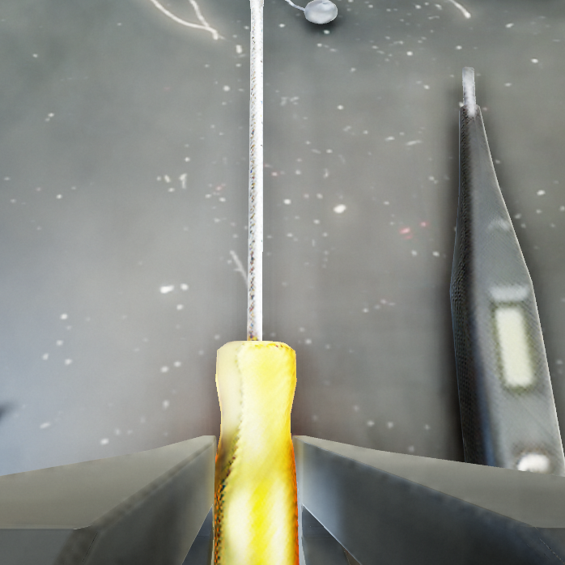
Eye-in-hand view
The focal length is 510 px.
Straight-line distance, the thermistor seen at (324, 13) to the yellow handled screwdriver seen at (258, 540): 136 millimetres.
The scene depth at the thermistor seen at (324, 13) is 145 millimetres.
Comparing the yellow handled screwdriver seen at (258, 540) and the spot at (259, 188), the more distant object is the spot at (259, 188).
Measured from the camera, the spot at (173, 247) is 127 millimetres away.
